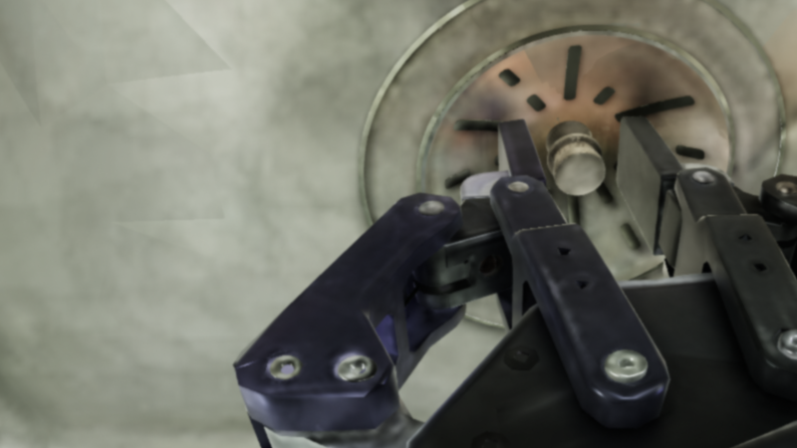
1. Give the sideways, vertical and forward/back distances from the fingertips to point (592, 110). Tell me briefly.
Should be 0.006 meters right, 0.011 meters up and 0.005 meters forward.
